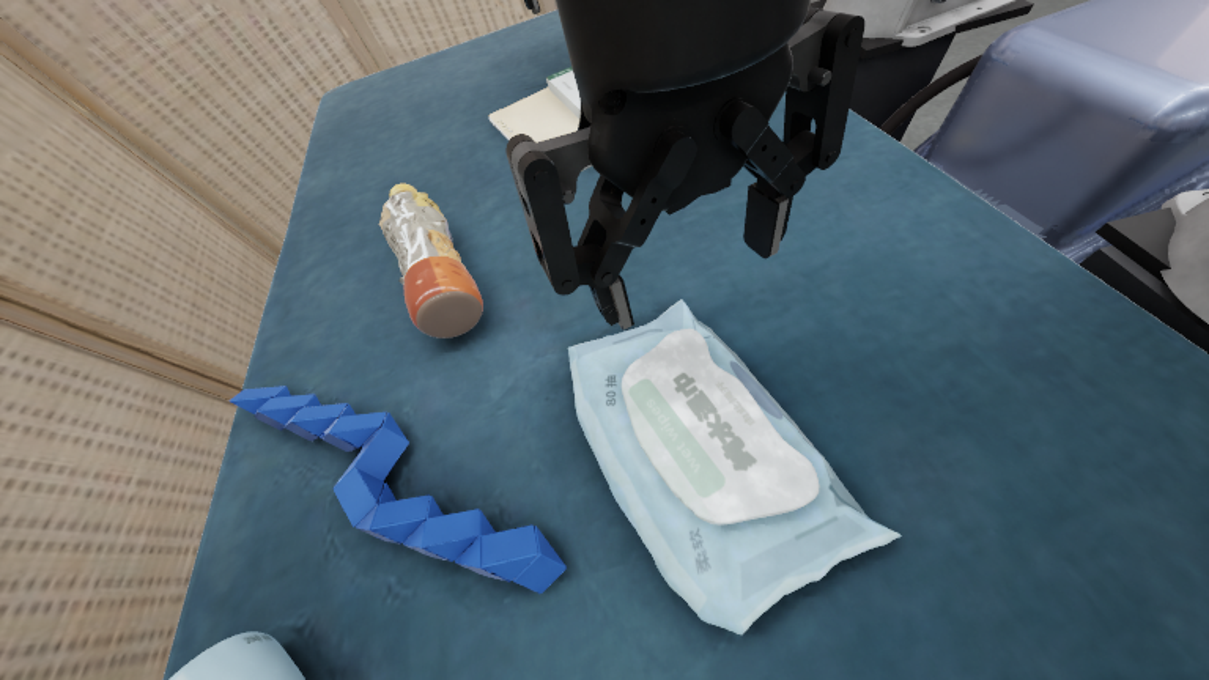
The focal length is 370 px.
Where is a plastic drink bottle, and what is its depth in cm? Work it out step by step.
Position in the image: (435, 310)
Endpoints: (401, 273), (459, 254)
Size in the image = √((459 − 401)² + (273 − 254)²) = 61 px
True size ≈ 5.4 cm
Depth = focal length × true size / size in the image = 370 × 5.4 / 61 = 32.8 cm
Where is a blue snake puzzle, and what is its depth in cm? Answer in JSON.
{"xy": [506, 559], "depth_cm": 21.2}
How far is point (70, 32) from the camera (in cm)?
63.7
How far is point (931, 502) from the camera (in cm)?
21.7
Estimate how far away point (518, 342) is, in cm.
32.9
